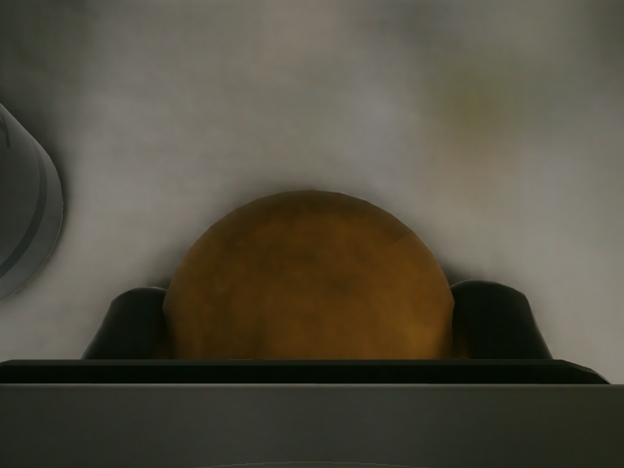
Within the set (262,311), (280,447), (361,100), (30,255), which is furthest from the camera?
(361,100)

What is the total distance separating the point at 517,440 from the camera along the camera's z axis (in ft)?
0.059

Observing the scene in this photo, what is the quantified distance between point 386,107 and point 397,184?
0.81 inches

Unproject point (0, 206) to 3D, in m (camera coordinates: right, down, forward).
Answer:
(-0.059, -0.005, 0.125)

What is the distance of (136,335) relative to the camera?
0.374 feet

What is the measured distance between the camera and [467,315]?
11.9 centimetres

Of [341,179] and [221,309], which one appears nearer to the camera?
[221,309]

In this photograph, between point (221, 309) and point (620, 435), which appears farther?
point (221, 309)

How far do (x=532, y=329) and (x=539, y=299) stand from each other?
0.035m

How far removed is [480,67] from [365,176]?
0.042 metres

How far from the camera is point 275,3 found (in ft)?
0.565

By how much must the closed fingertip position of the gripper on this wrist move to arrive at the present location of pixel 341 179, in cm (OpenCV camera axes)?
(0.7, -2.5, 2.0)

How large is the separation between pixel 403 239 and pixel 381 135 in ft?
0.147

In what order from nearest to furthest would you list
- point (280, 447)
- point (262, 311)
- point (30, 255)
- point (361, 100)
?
point (280, 447) < point (262, 311) < point (30, 255) < point (361, 100)

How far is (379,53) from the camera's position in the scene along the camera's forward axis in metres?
0.168

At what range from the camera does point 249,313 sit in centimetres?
11.1

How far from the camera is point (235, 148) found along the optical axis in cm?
16.0

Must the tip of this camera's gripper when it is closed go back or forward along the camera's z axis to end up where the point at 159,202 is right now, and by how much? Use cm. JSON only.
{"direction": "forward", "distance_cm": 1.9}

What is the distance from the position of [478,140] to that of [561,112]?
0.072ft

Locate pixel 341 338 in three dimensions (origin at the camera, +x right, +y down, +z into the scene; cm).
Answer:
(0.5, 1.7, 10.9)

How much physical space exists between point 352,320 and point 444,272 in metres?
0.047

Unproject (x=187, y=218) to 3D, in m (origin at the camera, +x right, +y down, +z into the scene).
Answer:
(-0.029, -0.004, 0.155)

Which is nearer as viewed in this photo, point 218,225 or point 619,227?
point 218,225

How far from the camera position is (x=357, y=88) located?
165 mm

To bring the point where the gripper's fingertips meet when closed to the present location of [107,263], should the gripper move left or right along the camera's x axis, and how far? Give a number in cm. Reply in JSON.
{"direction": "left", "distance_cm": 4.7}

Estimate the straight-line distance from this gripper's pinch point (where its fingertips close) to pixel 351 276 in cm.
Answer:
2.6

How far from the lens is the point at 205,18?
171 millimetres
